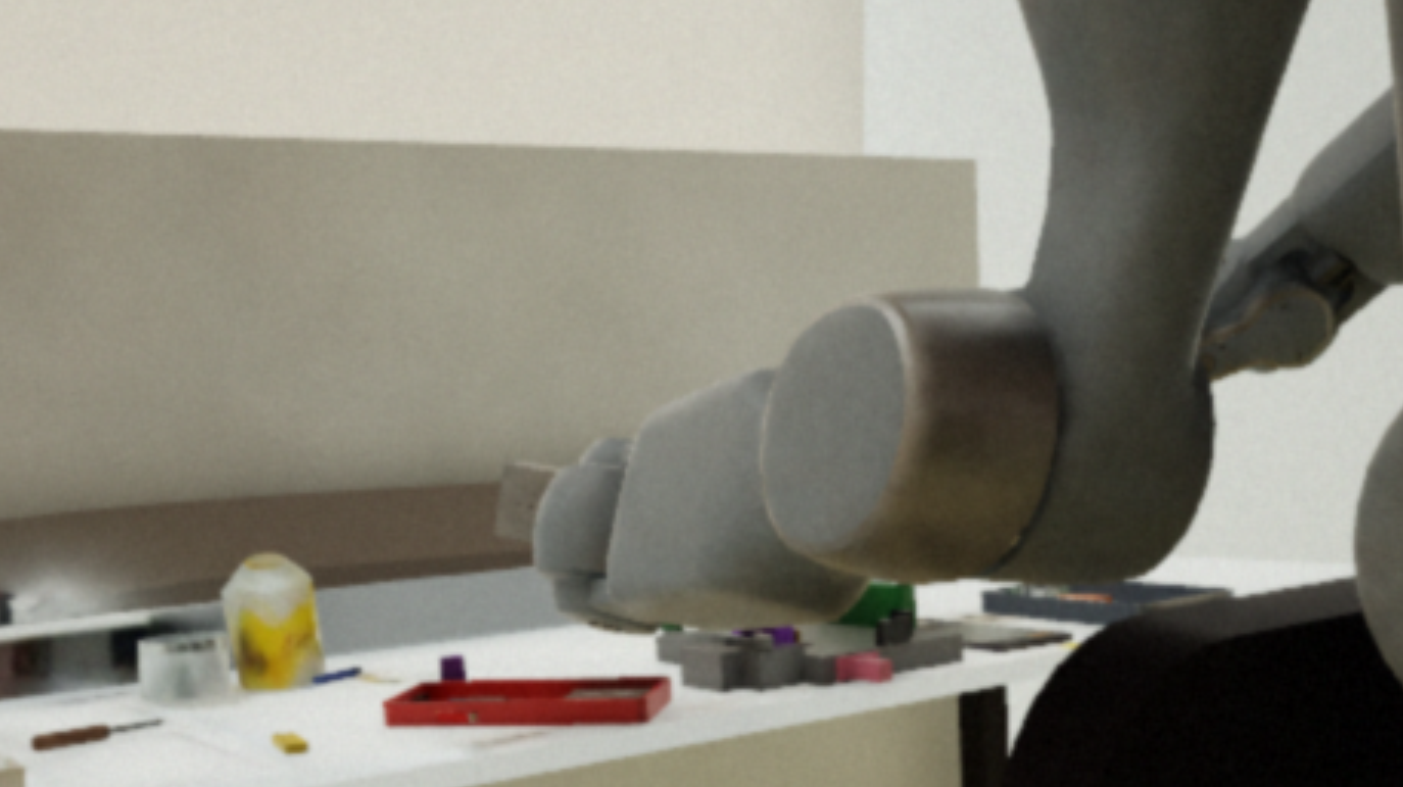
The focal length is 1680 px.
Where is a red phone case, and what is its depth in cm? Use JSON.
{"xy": [519, 693], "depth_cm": 112.6}
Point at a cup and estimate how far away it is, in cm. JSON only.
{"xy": [197, 675], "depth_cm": 124.1}
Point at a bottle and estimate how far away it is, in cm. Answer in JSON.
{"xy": [274, 653], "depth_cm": 125.7}
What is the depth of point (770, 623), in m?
0.73
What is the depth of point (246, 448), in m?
1.51
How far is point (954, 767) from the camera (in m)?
2.00
